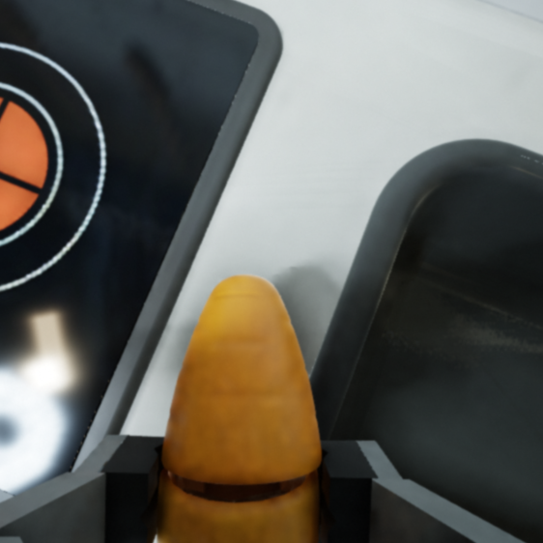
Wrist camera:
Distance (the carrot @ [245, 420], point [122, 346]) ... 62 millimeters
the carrot @ [245, 420] observed depth ... 63 millimeters
distance from camera to point [490, 144] ... 119 millimeters
point [532, 357] or point [444, 15] in front ... Point [444, 15]
point [532, 357] distance from point [444, 15] ... 165 millimeters
greater camera distance (point [20, 138], point [357, 459]) ... Point [20, 138]
camera-to-point [14, 137] distance ... 113 millimeters
point [122, 346] depth from viewpoint ... 107 millimeters
